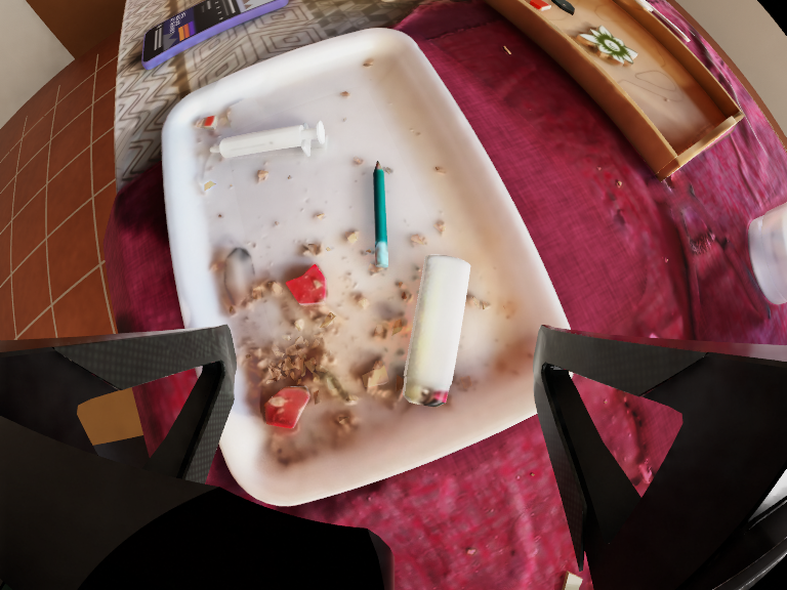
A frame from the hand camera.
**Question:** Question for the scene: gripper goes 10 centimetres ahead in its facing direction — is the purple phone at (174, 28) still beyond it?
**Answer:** yes

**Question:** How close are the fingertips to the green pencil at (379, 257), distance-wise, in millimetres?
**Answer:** 101 millimetres, roughly.

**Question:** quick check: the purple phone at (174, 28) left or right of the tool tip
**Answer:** Should be left.

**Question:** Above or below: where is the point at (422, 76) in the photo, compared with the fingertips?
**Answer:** The point at (422, 76) appears above the fingertips in the photo.

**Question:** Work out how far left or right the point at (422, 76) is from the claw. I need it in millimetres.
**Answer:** Roughly 23 millimetres to the right.

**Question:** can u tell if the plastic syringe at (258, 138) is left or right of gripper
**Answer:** Left, that's it.

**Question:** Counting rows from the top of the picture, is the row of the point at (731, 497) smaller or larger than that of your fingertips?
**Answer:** The row number is larger for the point at (731, 497).

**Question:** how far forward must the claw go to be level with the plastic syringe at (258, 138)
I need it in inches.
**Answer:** Still 5.3 inches.

